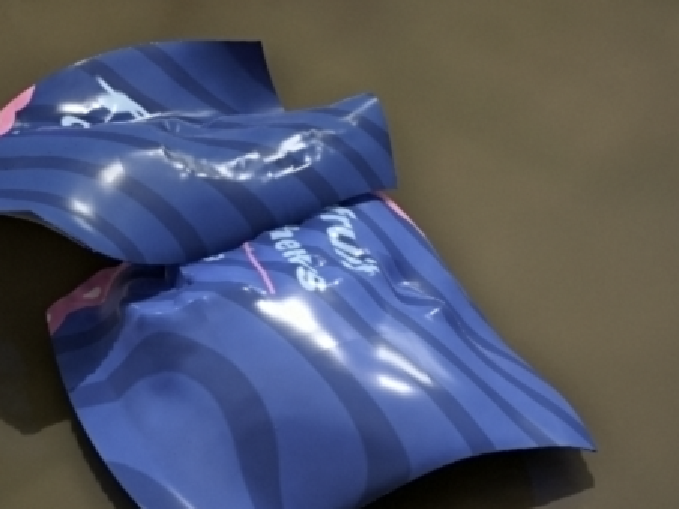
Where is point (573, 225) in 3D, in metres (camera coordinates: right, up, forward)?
(0.040, 0.005, 0.521)

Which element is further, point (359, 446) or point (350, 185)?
point (350, 185)

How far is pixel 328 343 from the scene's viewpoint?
0.47 meters

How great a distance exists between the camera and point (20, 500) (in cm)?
48.2

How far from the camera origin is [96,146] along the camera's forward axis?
0.49m

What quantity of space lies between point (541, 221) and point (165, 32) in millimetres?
82

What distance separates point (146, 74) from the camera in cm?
53.1

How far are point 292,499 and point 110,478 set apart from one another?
31mm

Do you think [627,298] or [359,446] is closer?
[359,446]

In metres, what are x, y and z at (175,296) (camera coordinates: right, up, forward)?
(-0.026, -0.007, 0.487)

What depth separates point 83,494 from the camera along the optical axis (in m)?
0.48

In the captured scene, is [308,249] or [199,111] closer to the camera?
[308,249]

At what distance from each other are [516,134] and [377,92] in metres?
0.03

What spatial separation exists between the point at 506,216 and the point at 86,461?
87 mm

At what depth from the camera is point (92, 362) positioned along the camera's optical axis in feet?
1.62

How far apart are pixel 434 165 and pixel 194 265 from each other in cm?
5.9

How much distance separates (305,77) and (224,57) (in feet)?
0.06

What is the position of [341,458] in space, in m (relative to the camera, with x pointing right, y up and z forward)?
(0.000, -0.031, 0.472)

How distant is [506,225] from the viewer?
1.710 feet

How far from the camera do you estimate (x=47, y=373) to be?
50.0 cm

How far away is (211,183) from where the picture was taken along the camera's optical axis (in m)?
0.49
